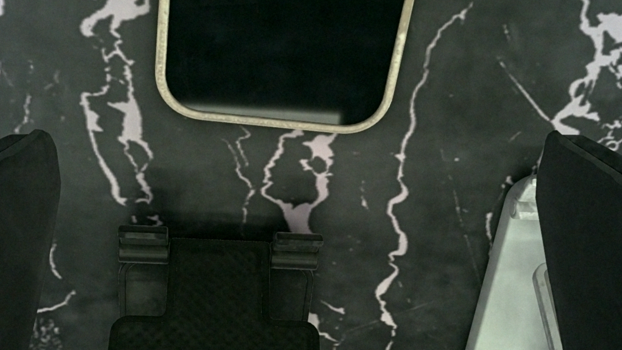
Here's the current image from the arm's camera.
which is deeper pixel (274, 108) or pixel (362, 220) Answer: Pixel (362, 220).
Between pixel (13, 343) and pixel (561, 52), which is nearer the lens? Answer: Pixel (13, 343).
Distance, pixel (362, 220) to pixel (13, 343), in m? Answer: Around 0.179 m.
the depth at pixel (427, 323), in m? Answer: Around 0.312 m.
Distance, pixel (429, 212) to pixel (427, 323), in m? Answer: Around 0.055 m.
If I'm looking through this camera, how far away is pixel (386, 264), in m? Answer: Around 0.295 m.
